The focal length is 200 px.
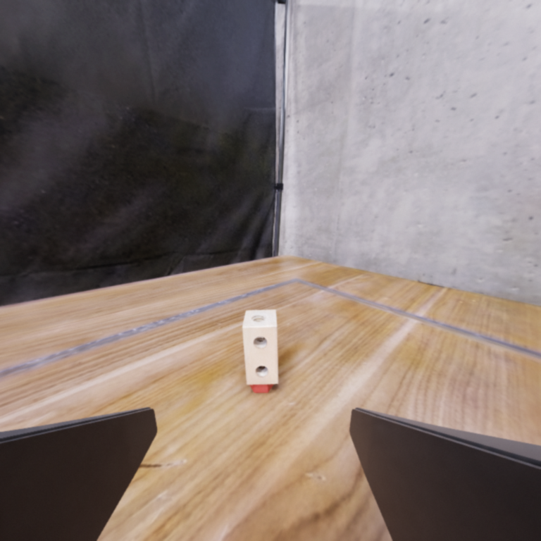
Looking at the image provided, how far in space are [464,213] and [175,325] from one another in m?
0.61

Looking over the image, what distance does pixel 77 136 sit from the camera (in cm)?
41.6

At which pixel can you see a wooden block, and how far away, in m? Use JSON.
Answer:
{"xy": [255, 333], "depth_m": 0.173}

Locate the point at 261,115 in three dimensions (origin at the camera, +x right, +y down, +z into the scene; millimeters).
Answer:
(-30, -523, 690)

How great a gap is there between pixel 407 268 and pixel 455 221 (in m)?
0.14

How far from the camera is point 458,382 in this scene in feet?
0.68

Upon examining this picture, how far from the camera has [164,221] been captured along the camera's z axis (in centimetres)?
55.2

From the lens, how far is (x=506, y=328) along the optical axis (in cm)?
30.6

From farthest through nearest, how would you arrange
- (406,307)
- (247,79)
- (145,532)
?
(247,79) > (406,307) > (145,532)

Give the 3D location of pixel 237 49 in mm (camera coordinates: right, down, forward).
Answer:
(-97, -640, 594)

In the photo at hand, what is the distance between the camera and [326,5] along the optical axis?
599 millimetres

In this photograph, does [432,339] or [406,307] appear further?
[406,307]

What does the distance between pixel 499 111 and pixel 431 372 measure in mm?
507

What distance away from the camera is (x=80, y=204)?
435 mm

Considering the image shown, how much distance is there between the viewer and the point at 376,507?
4.71 inches

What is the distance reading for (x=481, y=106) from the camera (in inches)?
15.72

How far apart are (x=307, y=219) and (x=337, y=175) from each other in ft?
0.59
